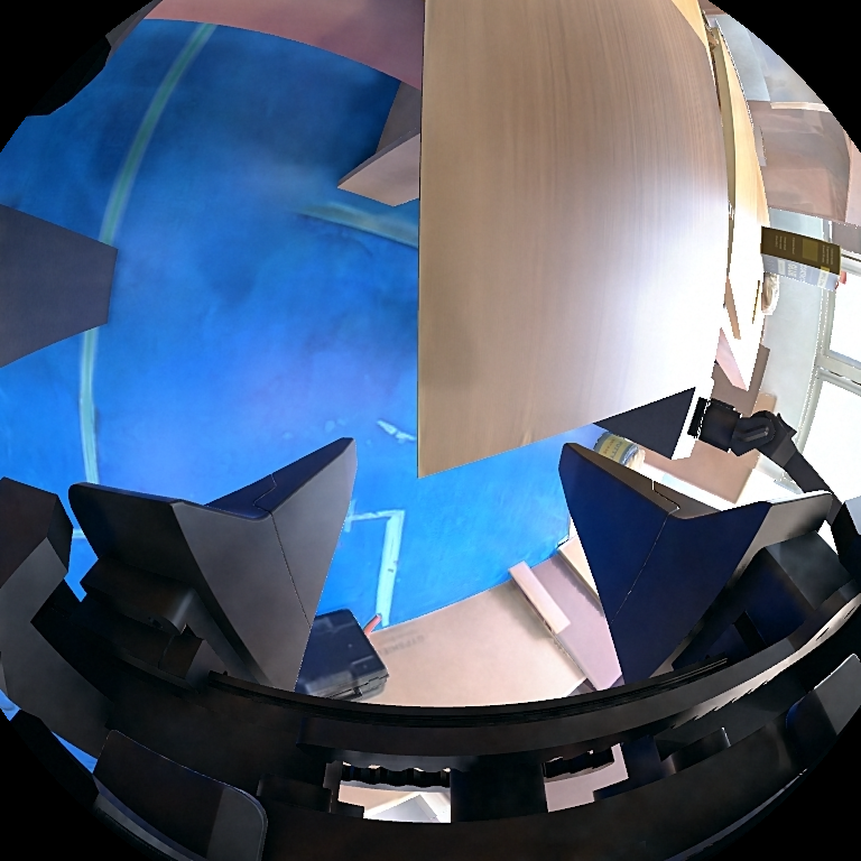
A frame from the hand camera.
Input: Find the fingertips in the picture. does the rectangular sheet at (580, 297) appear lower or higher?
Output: Higher.
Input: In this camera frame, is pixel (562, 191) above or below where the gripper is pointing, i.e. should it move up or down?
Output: Up.
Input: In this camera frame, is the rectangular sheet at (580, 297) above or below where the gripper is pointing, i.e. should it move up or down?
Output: Up.
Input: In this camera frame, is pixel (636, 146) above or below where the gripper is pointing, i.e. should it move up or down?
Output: Up.
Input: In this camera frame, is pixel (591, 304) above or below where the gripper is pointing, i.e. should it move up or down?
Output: Up.
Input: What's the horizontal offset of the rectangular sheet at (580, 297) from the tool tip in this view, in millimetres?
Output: Right by 57 millimetres.
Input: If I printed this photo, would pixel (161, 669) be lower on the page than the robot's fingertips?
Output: Yes.
